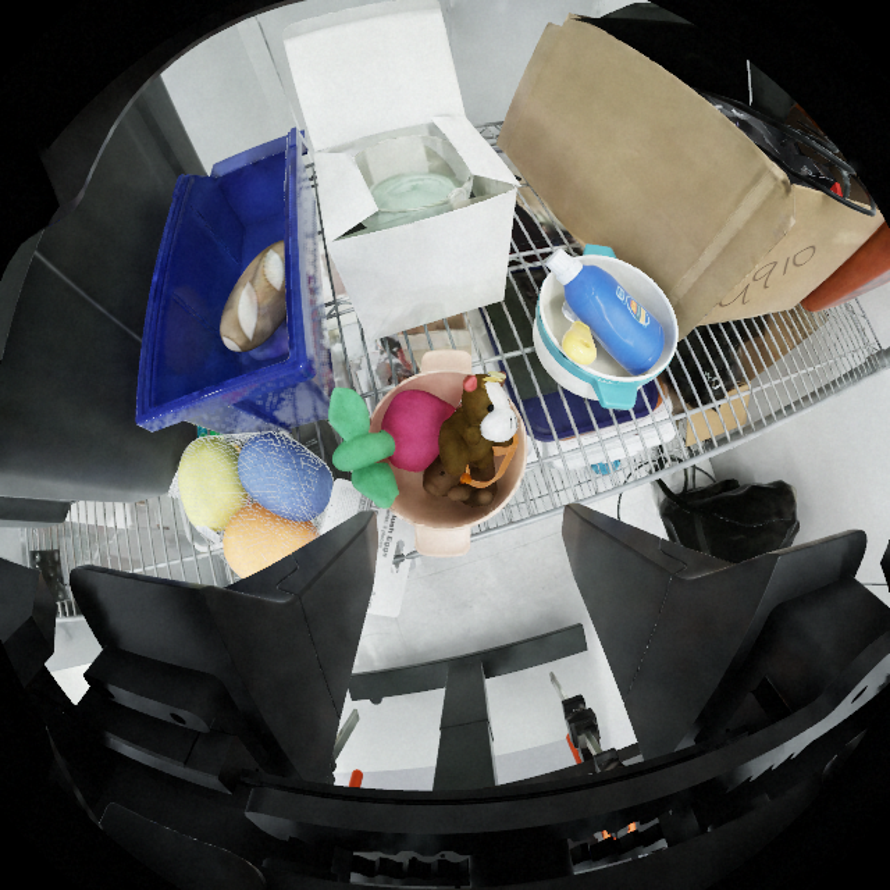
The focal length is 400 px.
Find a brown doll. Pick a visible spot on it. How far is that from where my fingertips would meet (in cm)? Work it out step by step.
Where the fingertips would meet: pixel (471, 526), depth ≈ 11.1 cm
Brown doll: pixel (480, 392), depth ≈ 25.8 cm
Ahead = object depth - fingertip depth = 25.8 - 11.1 = 14.7 cm
Right of the fingertips ≈ 1.6 cm
Down from the fingertips ≈ -5.7 cm
Straight-line distance = sqrt(ahead^2 + right^2 + down^2) = sqrt(14.7^2 + 1.6^2 + (-5.7)^2) = 15.8 cm
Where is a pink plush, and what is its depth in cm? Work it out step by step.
Position in the image: (409, 433)
Edge pixels: (359, 491), (395, 396)
Span in the image = sqrt((395 - 359)^2 + (491 - 396)^2) = 102 px
Actual span ≈ 7.5 cm
Distance from the camera = focal length * actual span / span in the image = 400 * 7.5 / 102 = 29.4 cm
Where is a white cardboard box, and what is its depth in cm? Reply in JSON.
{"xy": [398, 52], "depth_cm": 21.9}
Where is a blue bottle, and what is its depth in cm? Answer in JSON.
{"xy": [602, 292], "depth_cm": 28.1}
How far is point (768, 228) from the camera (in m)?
0.182
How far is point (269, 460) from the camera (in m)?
0.275
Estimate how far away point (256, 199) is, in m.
0.383
